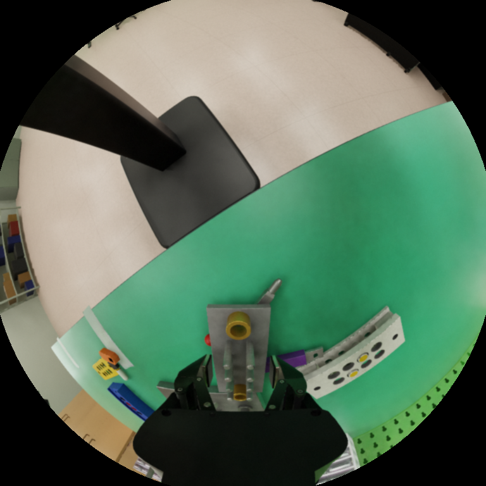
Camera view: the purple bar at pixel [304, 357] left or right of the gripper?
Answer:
Right!
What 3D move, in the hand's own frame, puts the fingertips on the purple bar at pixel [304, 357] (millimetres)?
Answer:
The hand-frame displacement from the fingertips to the purple bar at pixel [304, 357] is 76 mm right, 20 mm down and 36 mm forward.
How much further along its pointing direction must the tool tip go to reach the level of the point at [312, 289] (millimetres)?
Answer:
Around 25 mm to go.
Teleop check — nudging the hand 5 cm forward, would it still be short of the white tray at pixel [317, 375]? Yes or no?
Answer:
No.
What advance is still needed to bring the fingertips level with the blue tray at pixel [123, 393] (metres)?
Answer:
About 0.114 m along the axis.
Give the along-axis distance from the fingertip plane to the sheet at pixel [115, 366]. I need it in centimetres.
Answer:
10.0 cm.
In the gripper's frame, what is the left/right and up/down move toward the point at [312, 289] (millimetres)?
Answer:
In the gripper's own frame, pointing the fingers straight at the point at [312, 289] calls for a shift of 75 mm right and 69 mm up.
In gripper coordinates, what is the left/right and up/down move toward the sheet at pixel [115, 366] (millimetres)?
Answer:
It's 257 mm left and 126 mm down in the gripper's frame.
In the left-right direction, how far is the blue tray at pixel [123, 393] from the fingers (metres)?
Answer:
I'd say 0.275 m left.
